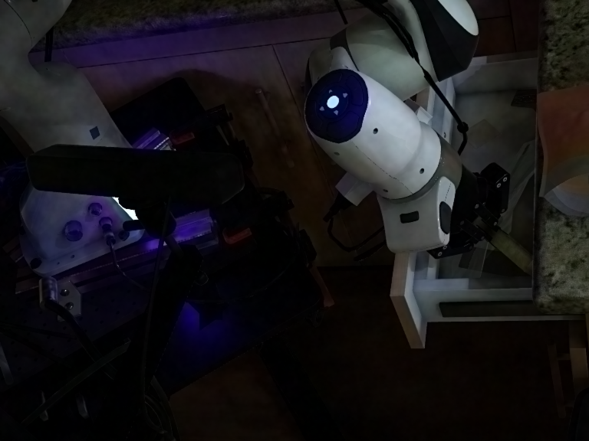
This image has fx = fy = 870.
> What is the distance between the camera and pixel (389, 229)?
Approximately 0.902 m
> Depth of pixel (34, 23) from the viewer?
Approximately 1.004 m
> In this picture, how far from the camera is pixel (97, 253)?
Approximately 1.190 m
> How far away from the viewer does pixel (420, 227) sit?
Approximately 0.879 m
